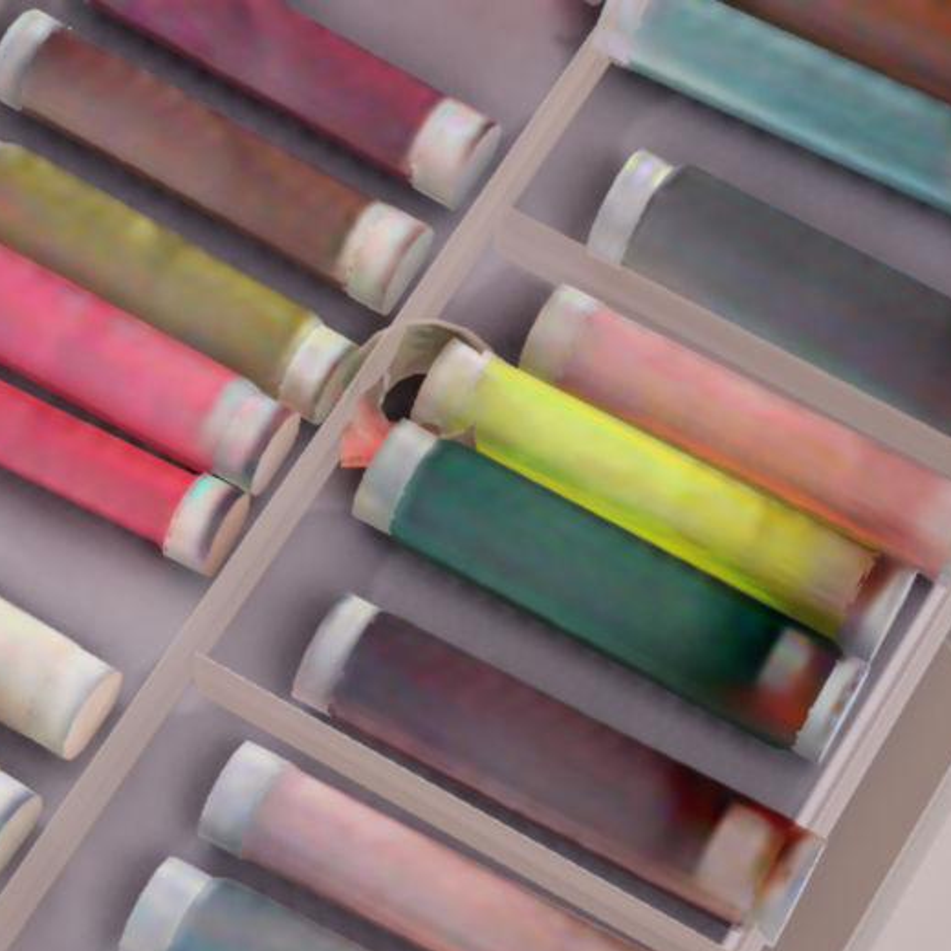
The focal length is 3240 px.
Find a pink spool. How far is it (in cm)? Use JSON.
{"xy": [224, 420], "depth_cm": 41.4}
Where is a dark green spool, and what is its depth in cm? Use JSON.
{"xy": [550, 561], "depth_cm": 40.5}
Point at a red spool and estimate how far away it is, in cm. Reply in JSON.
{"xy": [33, 427], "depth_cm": 41.4}
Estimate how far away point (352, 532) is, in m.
0.420
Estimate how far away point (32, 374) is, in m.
0.422
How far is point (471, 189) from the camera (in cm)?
43.8
